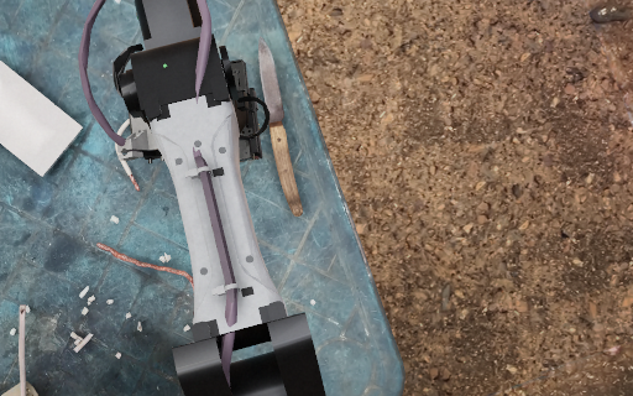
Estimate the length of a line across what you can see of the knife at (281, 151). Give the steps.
True span ≈ 20.6 cm
Opposite edges: (260, 36), (294, 216)
Span in pixels = √((294 − 260)² + (216 − 36)²) = 183 px
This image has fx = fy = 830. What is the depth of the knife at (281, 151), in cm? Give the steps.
Distance from the camera = focal length × true span ÷ span in pixels = 830 × 20.6 ÷ 183 = 93.4 cm
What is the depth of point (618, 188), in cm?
175.4
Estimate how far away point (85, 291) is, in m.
0.929
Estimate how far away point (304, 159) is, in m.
0.955
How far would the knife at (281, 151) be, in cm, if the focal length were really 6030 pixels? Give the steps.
Distance from the camera = focal length × true span ÷ span in pixels = 6030 × 20.6 ÷ 183 = 678.8 cm
